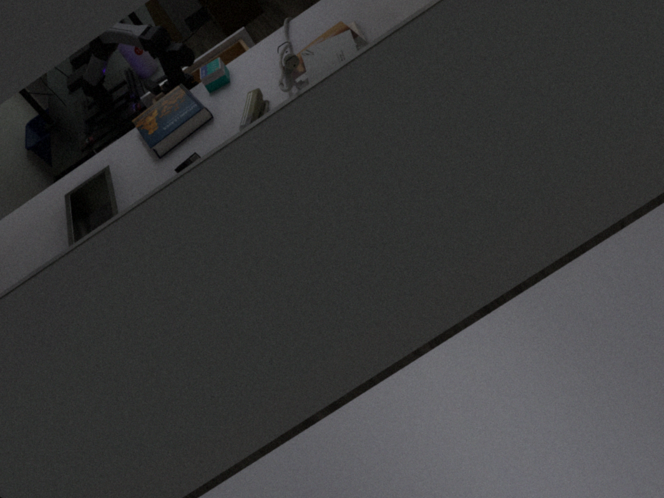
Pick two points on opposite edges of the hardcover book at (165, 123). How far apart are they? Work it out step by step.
True size ~ 19.3 cm
Endpoints: (144, 140), (198, 99)
Size in pixels = sqrt((198 - 144)**2 + (140 - 99)**2) = 68 px
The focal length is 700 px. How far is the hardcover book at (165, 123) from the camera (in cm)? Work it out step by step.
Depth = focal length * true size / size in pixels = 700 * 19.3 / 68 = 198.7 cm
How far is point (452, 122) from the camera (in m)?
1.760
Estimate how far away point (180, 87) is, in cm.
212.8
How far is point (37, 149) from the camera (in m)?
3.920
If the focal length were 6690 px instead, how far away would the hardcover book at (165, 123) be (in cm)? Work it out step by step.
Depth = focal length * true size / size in pixels = 6690 * 19.3 / 68 = 1898.8 cm
